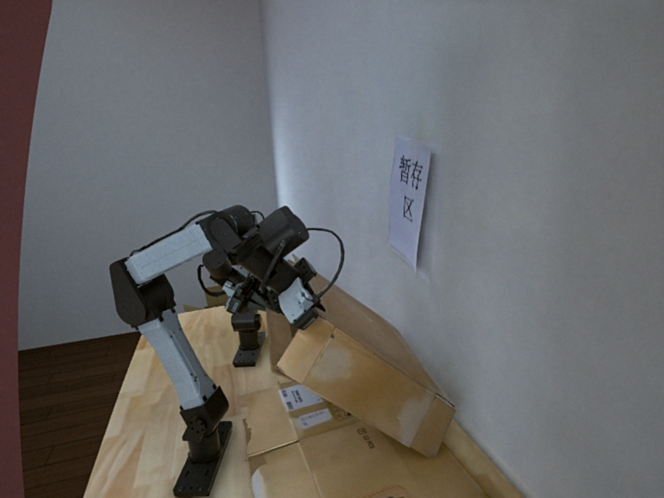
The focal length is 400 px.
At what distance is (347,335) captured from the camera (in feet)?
2.529

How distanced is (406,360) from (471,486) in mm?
268

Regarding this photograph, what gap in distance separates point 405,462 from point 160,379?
0.755 m

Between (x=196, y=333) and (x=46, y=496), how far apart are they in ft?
3.509

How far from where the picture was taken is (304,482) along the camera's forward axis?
30.86 inches

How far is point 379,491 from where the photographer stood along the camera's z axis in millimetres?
743

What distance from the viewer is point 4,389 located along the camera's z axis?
0.015 meters

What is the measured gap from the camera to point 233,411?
1.026 m

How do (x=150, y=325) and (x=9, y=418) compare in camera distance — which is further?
(x=150, y=325)

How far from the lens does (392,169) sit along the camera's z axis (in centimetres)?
109.4

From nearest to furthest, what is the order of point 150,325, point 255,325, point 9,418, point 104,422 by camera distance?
1. point 9,418
2. point 150,325
3. point 255,325
4. point 104,422

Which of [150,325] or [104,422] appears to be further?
[104,422]

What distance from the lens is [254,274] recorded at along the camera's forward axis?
0.699 metres

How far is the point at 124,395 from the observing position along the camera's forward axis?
111.3 centimetres

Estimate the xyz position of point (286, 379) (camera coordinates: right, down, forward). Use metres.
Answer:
(-0.130, 0.375, 1.148)

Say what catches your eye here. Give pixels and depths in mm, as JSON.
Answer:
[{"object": "white paper sign", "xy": [414, 156], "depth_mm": 968}, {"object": "brown cardboard box", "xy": [400, 388], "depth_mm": 810}]

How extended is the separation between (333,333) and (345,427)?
1.003ft

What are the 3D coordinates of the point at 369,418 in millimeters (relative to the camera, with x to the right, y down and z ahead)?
(74, 331, 784)
